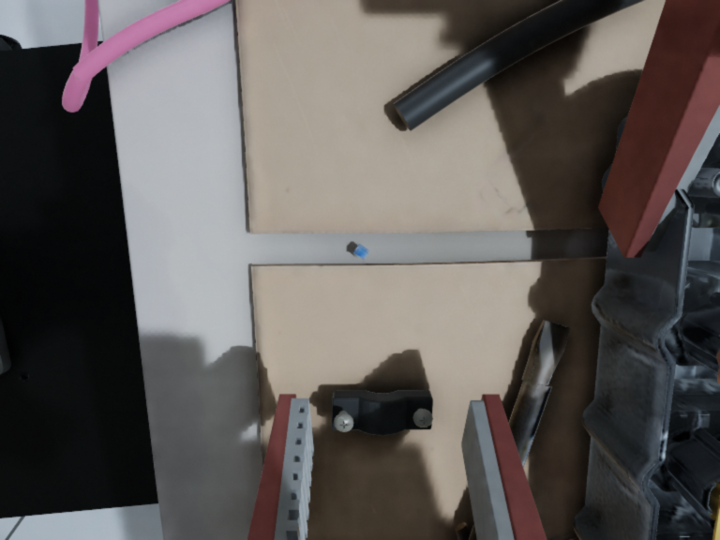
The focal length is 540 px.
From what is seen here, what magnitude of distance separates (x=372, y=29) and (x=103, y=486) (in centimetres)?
71.3

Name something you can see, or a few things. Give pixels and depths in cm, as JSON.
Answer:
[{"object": "small black cable clamp", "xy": [369, 408], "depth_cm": 14.3}, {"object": "pink cord", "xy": [90, 64], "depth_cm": 13.3}]

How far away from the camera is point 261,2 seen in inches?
5.35

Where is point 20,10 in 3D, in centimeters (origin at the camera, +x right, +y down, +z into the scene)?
(-54.1, -41.3, 86.1)

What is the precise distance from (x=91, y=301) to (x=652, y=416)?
64.1 cm

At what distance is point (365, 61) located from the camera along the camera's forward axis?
0.455ft

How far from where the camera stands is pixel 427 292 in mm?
150

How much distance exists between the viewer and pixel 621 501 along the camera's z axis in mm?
139

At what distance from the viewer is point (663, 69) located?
10.4 centimetres

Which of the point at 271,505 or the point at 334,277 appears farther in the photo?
the point at 334,277

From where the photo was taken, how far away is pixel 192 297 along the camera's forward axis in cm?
15.3

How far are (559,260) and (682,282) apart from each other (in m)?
0.038

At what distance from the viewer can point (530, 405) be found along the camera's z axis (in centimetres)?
14.8

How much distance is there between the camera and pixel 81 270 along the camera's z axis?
2.069 ft

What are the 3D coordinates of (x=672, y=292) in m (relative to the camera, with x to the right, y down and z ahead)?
(0.067, 0.005, 0.116)

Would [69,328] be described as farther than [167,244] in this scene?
Yes

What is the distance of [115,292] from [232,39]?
1.847ft

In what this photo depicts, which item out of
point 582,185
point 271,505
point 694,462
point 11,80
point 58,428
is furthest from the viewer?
point 58,428
